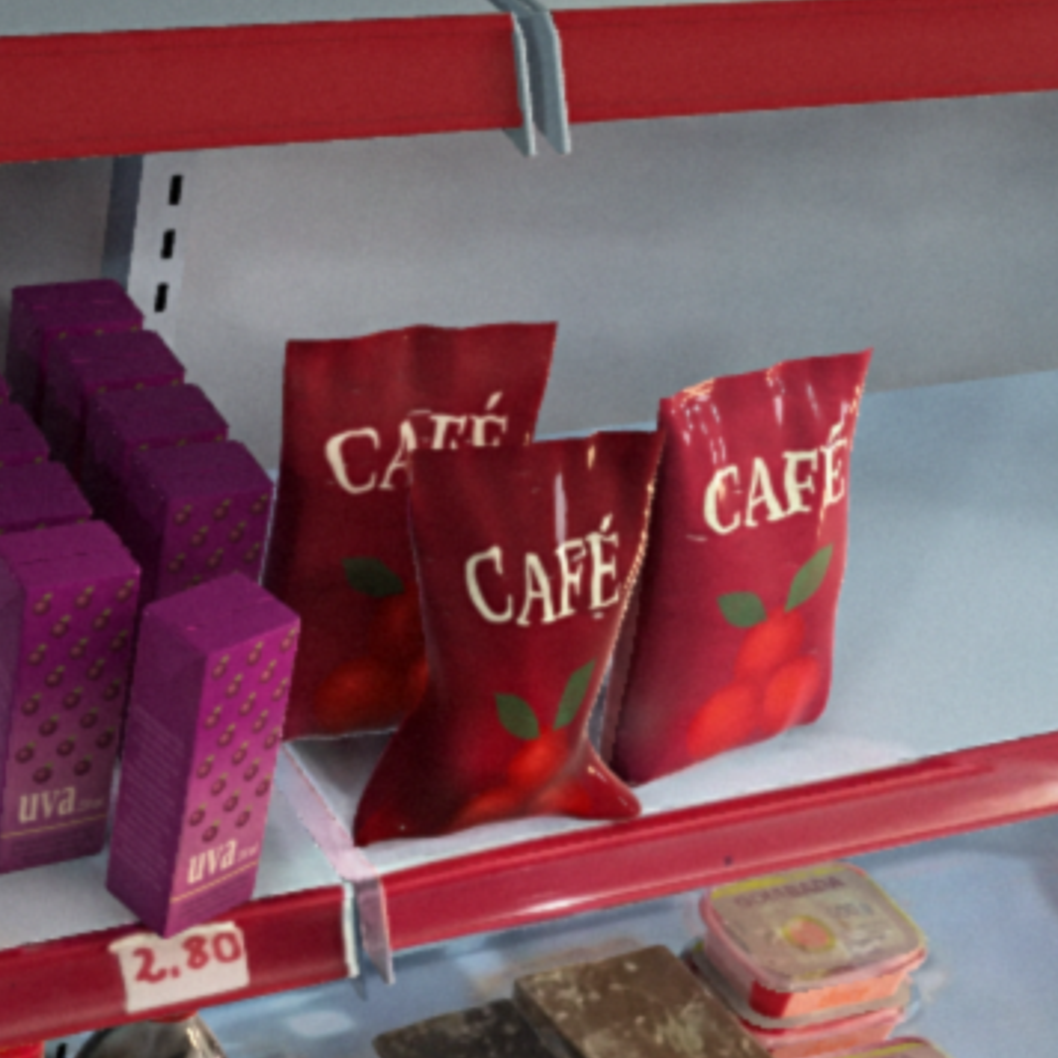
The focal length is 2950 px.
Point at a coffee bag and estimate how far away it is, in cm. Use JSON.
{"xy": [482, 557], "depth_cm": 116.6}
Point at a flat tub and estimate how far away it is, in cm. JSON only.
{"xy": [839, 952], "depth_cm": 156.7}
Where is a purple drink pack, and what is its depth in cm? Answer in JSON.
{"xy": [40, 705], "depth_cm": 111.5}
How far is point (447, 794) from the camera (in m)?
1.196
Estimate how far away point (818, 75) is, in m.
1.051
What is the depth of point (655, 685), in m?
1.252
